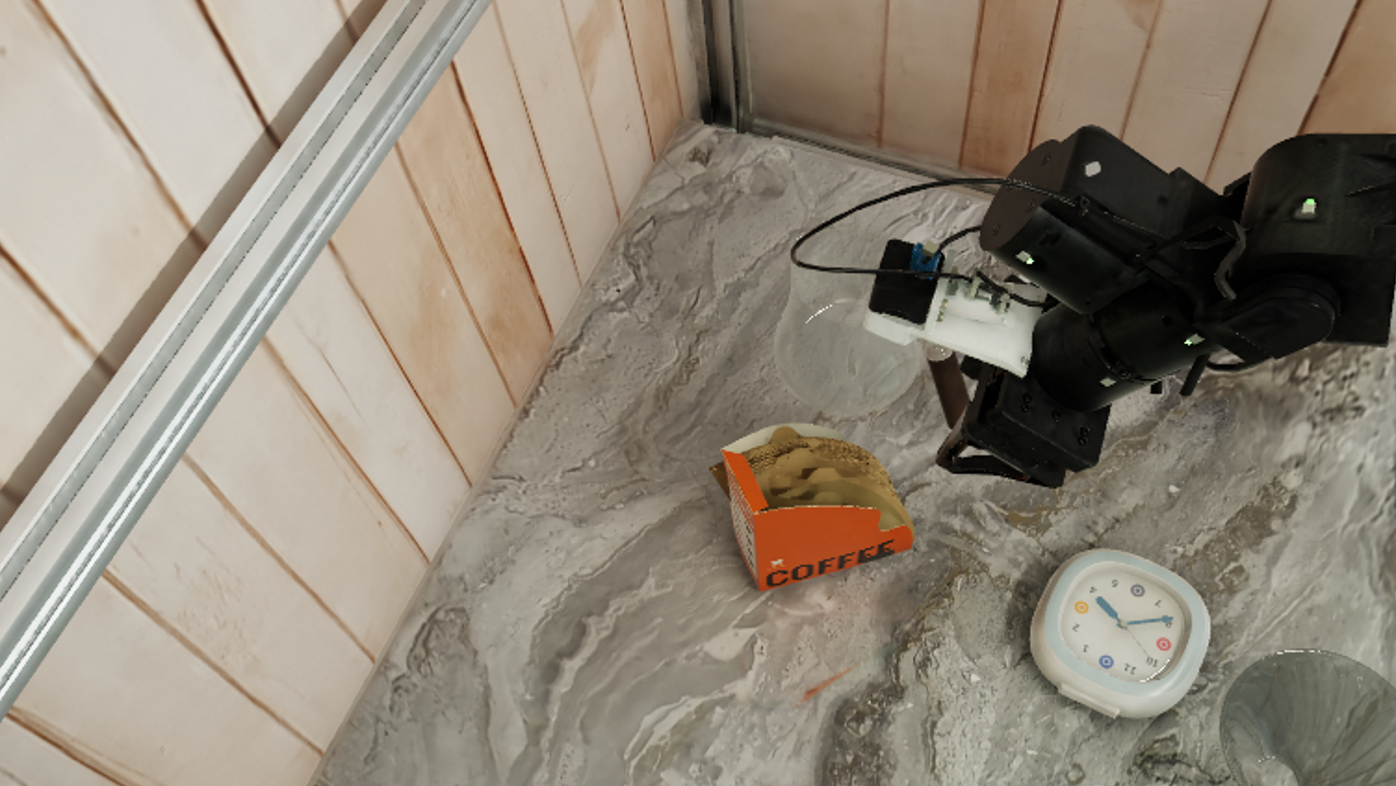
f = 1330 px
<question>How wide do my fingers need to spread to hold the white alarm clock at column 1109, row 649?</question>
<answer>4.1 in.</answer>
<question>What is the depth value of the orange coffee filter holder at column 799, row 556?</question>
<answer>33.9 in.</answer>
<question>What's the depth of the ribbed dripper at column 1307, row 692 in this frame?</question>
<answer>30.6 in.</answer>
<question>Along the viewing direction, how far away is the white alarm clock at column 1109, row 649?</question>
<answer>32.4 in.</answer>
